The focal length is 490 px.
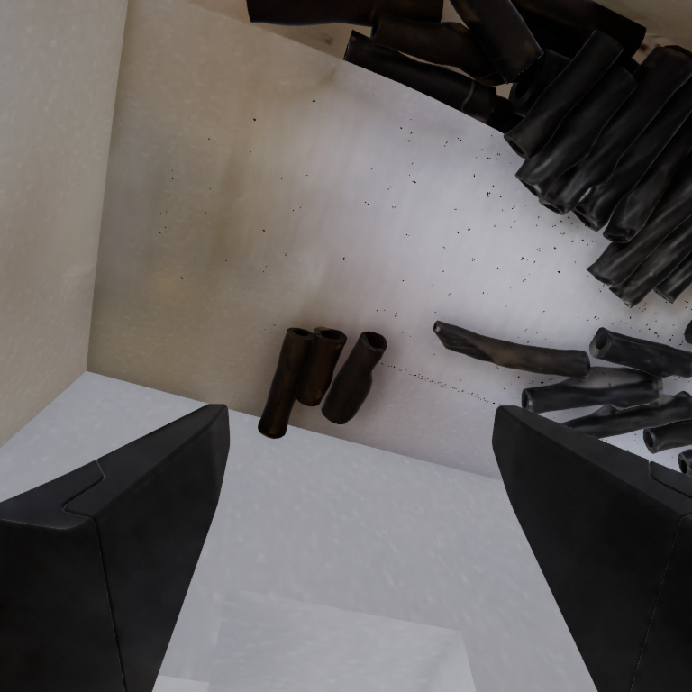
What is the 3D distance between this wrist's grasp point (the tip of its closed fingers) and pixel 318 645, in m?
0.098

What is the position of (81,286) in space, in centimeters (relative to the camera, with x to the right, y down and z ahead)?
(-9.6, -2.2, 17.8)

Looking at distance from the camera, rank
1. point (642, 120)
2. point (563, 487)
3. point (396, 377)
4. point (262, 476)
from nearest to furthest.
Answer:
point (563, 487) < point (642, 120) < point (262, 476) < point (396, 377)

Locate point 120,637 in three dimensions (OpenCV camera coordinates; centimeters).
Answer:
(-2.9, 3.7, 6.3)

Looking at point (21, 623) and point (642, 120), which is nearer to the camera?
point (21, 623)

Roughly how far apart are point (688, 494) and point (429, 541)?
140 millimetres

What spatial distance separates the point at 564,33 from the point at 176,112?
0.130 metres

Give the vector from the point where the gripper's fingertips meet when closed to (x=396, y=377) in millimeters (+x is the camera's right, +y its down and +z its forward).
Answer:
(18, -5, 103)

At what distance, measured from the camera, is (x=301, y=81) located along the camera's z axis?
0.517 ft

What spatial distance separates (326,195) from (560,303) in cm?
10.3

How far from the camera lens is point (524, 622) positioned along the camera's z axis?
0.175m

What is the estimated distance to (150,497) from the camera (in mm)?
70

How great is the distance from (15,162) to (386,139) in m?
0.108

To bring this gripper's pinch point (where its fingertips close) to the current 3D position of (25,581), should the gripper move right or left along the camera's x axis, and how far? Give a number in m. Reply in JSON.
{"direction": "left", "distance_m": 0.033}

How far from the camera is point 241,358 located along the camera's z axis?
0.206 meters

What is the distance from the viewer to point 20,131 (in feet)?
0.398

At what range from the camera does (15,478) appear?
0.504 ft

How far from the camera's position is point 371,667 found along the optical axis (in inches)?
6.71

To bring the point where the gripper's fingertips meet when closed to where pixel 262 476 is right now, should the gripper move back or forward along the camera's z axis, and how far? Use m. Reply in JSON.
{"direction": "forward", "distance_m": 0.081}

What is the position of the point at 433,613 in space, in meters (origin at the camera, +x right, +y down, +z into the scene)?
(0.030, 0.090, 0.165)

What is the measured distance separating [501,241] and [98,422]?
0.545 ft

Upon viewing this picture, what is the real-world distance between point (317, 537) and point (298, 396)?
0.056 metres

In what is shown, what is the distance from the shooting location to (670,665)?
0.061 meters

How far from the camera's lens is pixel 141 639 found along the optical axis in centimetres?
6.9

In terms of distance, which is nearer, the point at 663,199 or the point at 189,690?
the point at 189,690

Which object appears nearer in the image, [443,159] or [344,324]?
[443,159]

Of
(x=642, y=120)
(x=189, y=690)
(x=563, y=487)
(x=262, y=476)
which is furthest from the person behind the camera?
(x=262, y=476)
